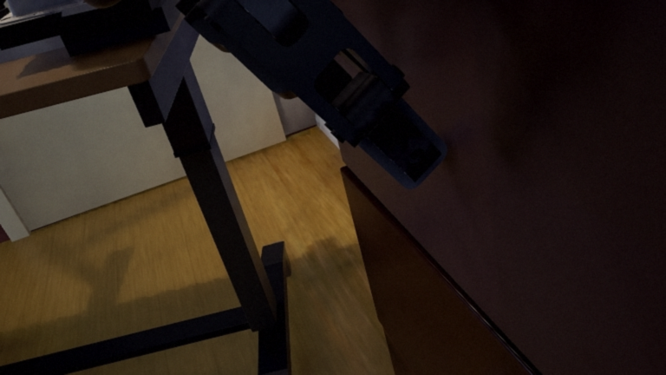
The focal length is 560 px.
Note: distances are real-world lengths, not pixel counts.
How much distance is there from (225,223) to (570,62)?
985mm

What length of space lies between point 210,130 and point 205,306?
723 mm

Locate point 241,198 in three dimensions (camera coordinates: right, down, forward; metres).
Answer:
(-0.339, 0.040, 2.077)

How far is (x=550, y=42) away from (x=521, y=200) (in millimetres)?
66

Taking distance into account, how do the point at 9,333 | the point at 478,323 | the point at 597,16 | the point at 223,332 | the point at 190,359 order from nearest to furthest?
the point at 597,16
the point at 478,323
the point at 223,332
the point at 190,359
the point at 9,333

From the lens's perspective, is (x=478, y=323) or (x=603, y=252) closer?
(x=603, y=252)

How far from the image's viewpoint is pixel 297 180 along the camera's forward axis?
2.099 metres

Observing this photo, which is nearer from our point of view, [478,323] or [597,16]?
[597,16]

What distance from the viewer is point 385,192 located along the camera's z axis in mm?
367

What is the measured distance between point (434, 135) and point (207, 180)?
0.883 meters

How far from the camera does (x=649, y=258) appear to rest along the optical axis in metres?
0.152

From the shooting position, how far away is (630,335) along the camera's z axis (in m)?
0.173

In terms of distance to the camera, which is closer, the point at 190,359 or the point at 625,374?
the point at 625,374

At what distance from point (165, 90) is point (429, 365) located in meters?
0.541

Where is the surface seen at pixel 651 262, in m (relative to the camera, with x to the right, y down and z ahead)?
(0.086, 0.020, 0.152)

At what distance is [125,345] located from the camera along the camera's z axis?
1.304 meters

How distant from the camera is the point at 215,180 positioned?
104.4 centimetres

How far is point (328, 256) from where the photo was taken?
166.2 centimetres

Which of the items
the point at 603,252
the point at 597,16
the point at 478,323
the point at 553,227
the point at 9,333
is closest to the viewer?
the point at 597,16

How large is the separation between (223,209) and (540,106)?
94.7 centimetres

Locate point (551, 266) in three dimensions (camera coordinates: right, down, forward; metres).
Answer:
(0.079, 0.029, 0.203)

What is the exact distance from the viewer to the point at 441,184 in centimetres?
27.1

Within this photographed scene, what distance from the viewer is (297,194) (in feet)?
6.584
